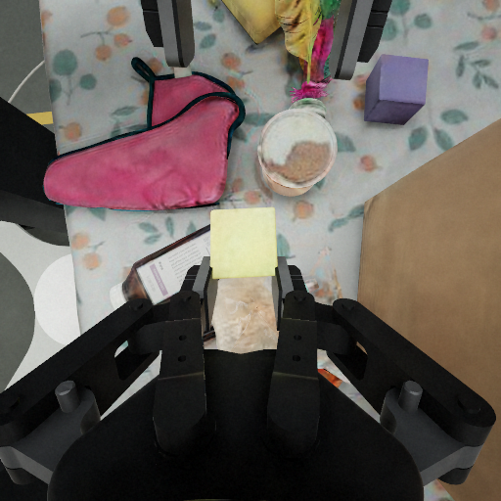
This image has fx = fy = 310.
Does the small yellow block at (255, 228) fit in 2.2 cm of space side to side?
No.

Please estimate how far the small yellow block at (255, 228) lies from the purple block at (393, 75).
28.5 cm.

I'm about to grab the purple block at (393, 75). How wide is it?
6.8 cm.

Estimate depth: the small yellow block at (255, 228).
15.2 cm.

